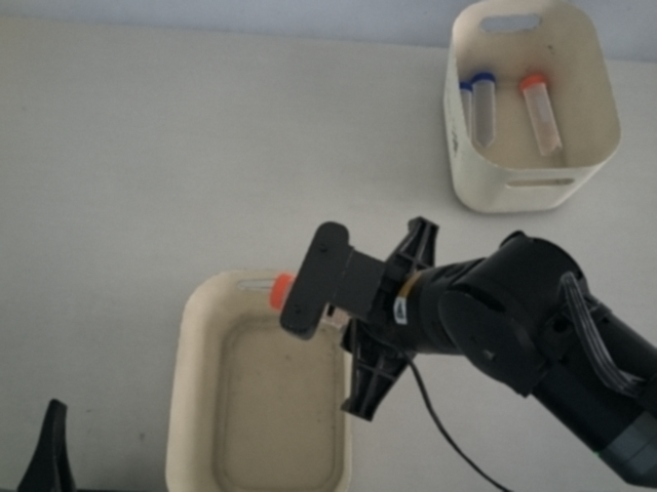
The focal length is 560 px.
**Tell me how far into the scene the blue capped tube located at [480, 106] sits, measured from the camera.
[A] 403 mm
[B] 791 mm**
[B]

**Tell me how far into the scene the red capped tube located at [545, 113] sits, measured from the camera.
[A] 509 mm
[B] 780 mm
[C] 332 mm
[D] 216 mm**
[B]

**Tell me how far into the scene the spot at [132, 114] sits, measured from the camera.
[A] 853 mm
[B] 1821 mm
[C] 399 mm
[D] 187 mm**
[A]

**Tell me how far into the scene the spot at [448, 158] sits, measured from the camera.
[A] 799 mm
[B] 184 mm
[C] 88 mm
[D] 383 mm**
[A]

**Tell me how far into the scene the spot at [116, 265] sits, measured from the camera.
[A] 763 mm
[B] 1309 mm**
[A]

